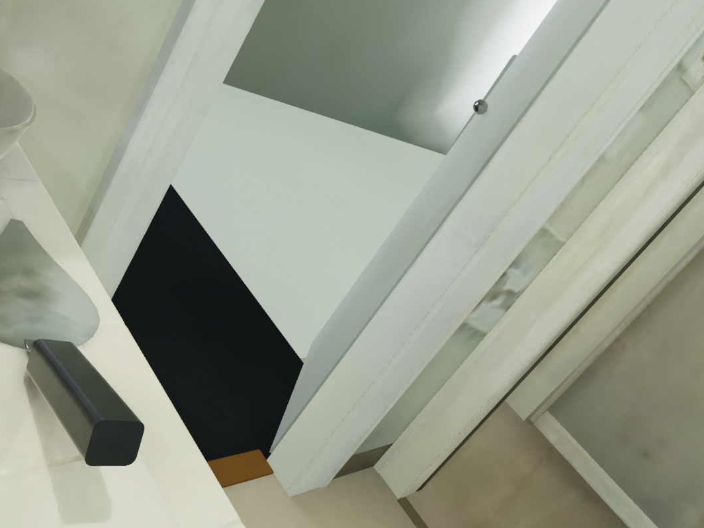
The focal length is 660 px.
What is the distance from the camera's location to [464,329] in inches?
65.18

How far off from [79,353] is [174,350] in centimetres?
161.2

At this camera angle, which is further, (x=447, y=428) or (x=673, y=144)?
(x=447, y=428)

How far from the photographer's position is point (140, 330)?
6.182 ft

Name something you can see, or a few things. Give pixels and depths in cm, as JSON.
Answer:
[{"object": "pie server", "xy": [40, 314], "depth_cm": 39.6}]

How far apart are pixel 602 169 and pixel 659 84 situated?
227 mm

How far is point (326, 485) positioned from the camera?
5.893 feet

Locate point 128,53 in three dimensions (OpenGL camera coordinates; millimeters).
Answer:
(-208, 195, -618)

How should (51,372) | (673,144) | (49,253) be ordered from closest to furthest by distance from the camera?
1. (51,372)
2. (49,253)
3. (673,144)

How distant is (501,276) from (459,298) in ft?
0.536

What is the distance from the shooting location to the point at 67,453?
1.087 feet

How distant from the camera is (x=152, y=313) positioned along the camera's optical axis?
197.4cm

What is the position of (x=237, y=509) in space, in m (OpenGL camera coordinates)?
(-0.273, -0.587, -1.565)

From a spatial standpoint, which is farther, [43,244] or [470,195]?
[470,195]

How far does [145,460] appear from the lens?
35.5 cm

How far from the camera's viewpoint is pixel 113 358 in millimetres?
403

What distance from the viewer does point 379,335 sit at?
60.18 inches

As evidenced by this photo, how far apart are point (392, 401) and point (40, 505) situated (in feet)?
4.548
